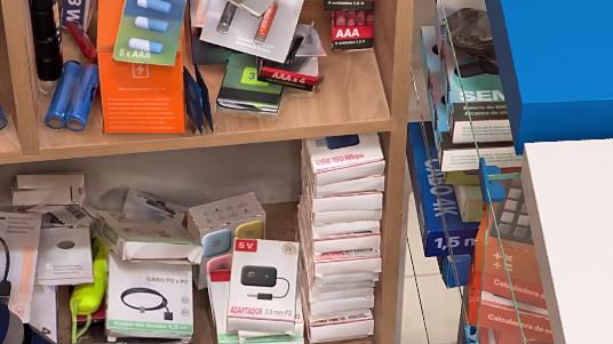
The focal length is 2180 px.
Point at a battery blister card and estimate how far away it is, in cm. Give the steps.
Pixel: (138, 28)
Endpoints: (120, 25), (179, 36)
Span in pixels = sqrt((179 - 120)^2 + (36 - 25)^2) = 60 px
Physical span: about 5.1 cm
Depth = focal length * physical span / span in pixels = 2180 * 5.1 / 60 = 185.3 cm
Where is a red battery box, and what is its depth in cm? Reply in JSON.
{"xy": [297, 70], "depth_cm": 190.7}
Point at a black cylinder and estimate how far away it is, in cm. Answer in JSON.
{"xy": [42, 25], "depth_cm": 186.1}
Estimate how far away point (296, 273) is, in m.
2.144
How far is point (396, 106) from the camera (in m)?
1.912
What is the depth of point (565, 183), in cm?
154.5
